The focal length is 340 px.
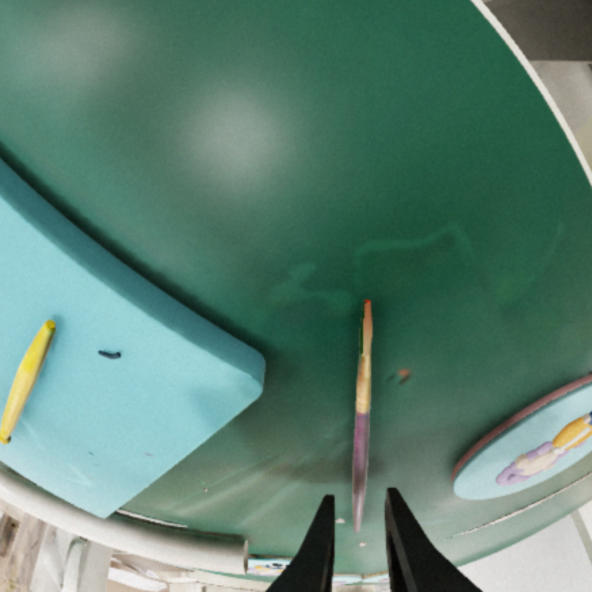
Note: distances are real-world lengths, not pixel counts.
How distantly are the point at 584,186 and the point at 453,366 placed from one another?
56 mm

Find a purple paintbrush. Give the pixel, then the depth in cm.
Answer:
[363, 359], 7.2 cm

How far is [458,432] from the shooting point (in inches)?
3.97

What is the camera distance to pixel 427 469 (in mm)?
117

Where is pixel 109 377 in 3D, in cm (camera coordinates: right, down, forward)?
(-4.6, 2.0, 7.2)

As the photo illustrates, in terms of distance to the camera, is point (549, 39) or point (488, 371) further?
point (549, 39)

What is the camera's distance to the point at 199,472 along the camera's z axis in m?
0.120

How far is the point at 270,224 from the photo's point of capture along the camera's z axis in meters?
0.060

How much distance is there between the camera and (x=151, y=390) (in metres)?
0.074

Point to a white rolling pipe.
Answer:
[174, 543]

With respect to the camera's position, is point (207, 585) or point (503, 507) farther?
point (207, 585)

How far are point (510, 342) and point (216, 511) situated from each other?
0.161 m

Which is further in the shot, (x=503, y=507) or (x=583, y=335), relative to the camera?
(x=503, y=507)

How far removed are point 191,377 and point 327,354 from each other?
0.103ft

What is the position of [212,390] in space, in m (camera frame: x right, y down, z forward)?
(-0.019, 0.021, 0.072)

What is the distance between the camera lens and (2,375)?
0.080m

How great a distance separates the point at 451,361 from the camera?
0.079m

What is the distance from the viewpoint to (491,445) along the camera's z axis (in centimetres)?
9.7

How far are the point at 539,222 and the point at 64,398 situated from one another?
0.430 feet
